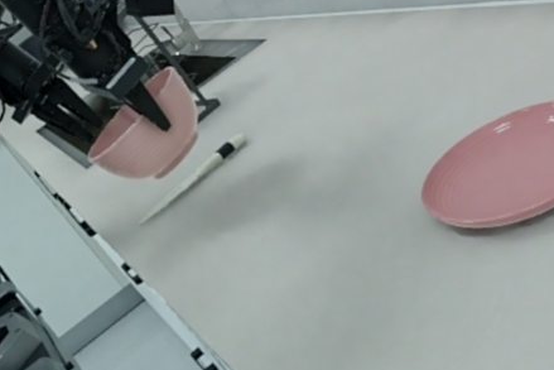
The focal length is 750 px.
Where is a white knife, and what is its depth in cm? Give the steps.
Location: (226, 150)
Edge pixels: (139, 222), (244, 134)
Size in pixels = sqrt((244 - 139)^2 + (222 - 134)^2) = 137 px
Physical size ≈ 19.7 cm
Depth = focal length * physical size / size in pixels = 750 * 19.7 / 137 = 107.8 cm
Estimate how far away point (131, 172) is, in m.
0.867
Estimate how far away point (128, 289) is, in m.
2.836
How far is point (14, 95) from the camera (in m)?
0.871
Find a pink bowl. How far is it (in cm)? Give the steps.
Location: (130, 134)
Edge pixels: (111, 174), (191, 94)
Size in pixels = sqrt((191 - 111)^2 + (174 - 94)^2) = 113 px
Physical size ≈ 13.2 cm
Depth = focal length * physical size / size in pixels = 750 * 13.2 / 113 = 87.6 cm
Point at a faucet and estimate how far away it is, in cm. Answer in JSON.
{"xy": [197, 43], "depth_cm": 179.0}
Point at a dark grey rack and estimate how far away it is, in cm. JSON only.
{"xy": [215, 102], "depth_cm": 130.8}
